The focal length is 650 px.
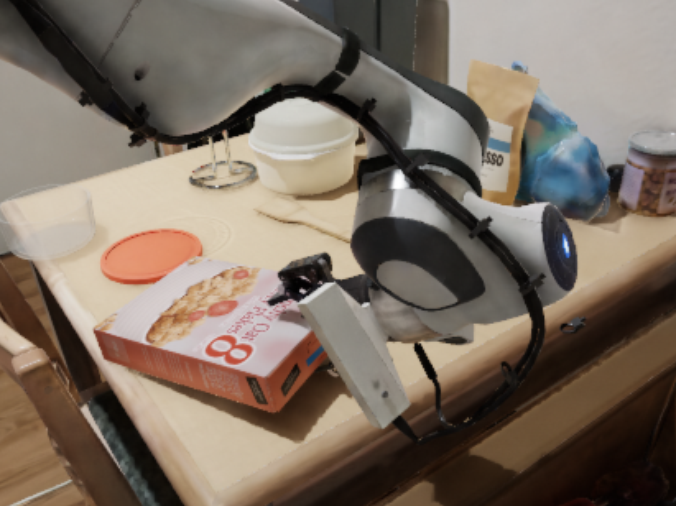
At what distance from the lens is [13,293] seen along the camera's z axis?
1044mm

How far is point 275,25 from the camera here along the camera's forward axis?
0.43 metres

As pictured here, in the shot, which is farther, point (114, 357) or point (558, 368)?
point (558, 368)

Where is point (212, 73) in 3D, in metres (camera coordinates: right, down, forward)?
(-0.075, -0.107, 0.382)

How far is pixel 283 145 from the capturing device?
113.6cm

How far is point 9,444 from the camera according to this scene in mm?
1734

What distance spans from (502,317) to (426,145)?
0.511 ft

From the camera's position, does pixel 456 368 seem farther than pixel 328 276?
Yes

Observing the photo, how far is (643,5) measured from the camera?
1038 millimetres

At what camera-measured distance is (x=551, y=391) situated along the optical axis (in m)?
0.84

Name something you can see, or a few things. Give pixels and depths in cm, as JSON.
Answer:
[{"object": "metal paper towel holder", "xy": [194, 183], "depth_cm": 123.5}, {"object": "cardboard food box", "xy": [217, 354], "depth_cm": 69.4}, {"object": "jar", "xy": [662, 151], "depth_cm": 100.1}, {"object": "white lidded container", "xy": [275, 178], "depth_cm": 117.5}, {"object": "clear bowl", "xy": [50, 211], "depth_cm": 111.3}]

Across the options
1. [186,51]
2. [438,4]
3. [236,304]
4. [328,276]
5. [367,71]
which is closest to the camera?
[186,51]

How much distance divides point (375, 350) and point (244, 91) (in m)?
0.27

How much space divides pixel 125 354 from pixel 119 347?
11 mm

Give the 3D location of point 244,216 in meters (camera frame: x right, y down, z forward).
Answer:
(-0.164, -0.065, 1.127)

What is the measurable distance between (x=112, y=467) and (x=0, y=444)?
1206 mm

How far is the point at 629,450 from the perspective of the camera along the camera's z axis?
893 mm

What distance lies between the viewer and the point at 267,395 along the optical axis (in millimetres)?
660
